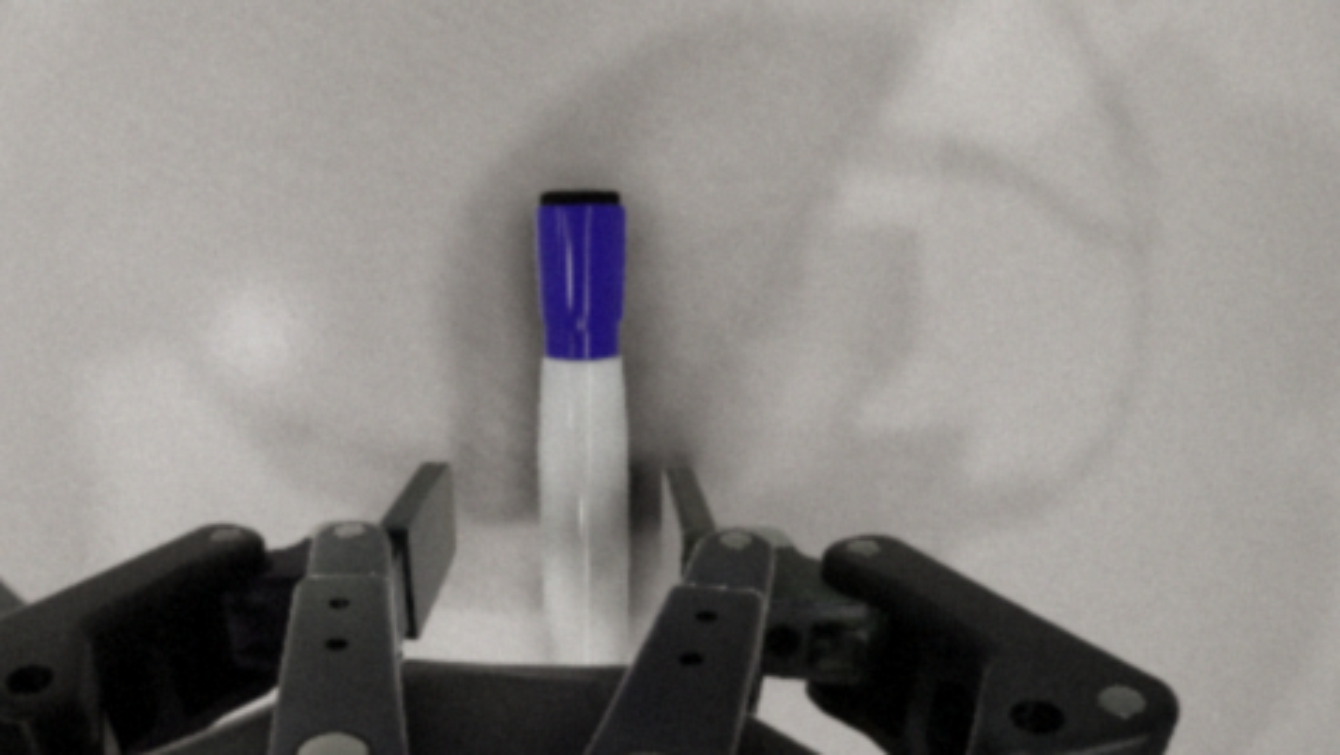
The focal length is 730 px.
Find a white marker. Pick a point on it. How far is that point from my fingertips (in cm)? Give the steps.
Where the fingertips would meet: at (558, 509), depth ≈ 15.1 cm
White marker: at (578, 395), depth ≈ 14.0 cm
Ahead = object depth − fingertip depth = 14.0 − 15.1 = -1.1 cm
Right of the fingertips ≈ 0.5 cm
Down from the fingertips ≈ -2.6 cm
Straight-line distance = √(ahead² + right² + down²) = √((-1.1)² + 0.5² + (-2.6)²) = 2.9 cm
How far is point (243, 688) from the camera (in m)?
0.091
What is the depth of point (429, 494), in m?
0.128
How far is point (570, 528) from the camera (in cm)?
14.2
